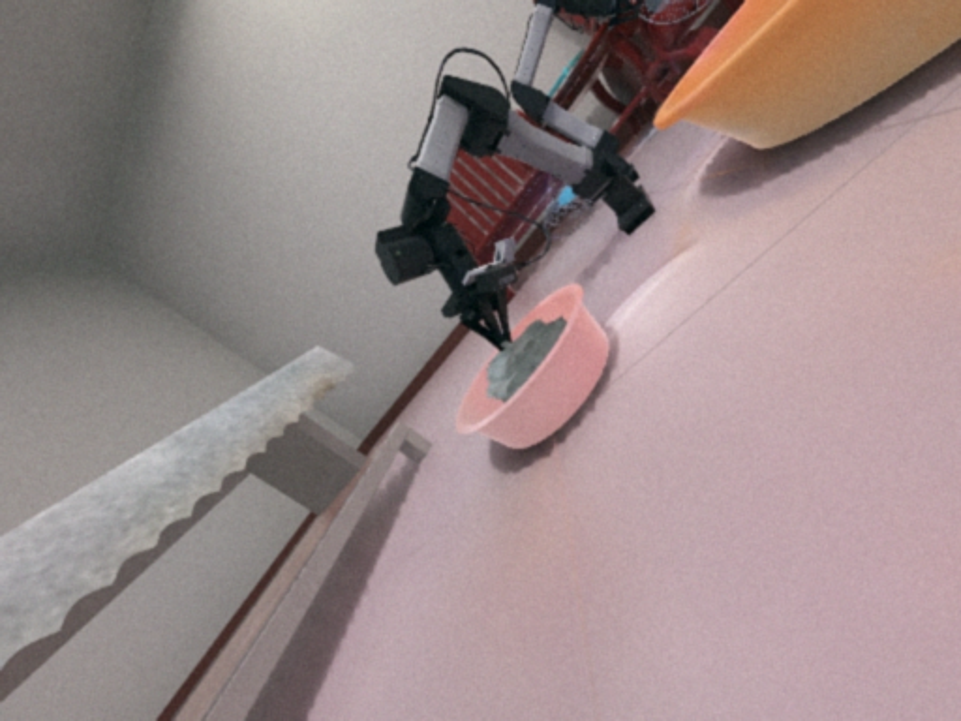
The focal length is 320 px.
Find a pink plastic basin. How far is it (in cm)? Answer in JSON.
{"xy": [554, 398], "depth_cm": 36.5}
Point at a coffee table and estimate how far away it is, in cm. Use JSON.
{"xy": [149, 509], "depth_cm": 42.0}
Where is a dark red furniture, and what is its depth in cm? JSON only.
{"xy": [605, 40], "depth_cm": 133.1}
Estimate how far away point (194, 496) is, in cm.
45.7
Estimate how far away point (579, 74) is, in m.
1.351
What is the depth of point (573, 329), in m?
0.370
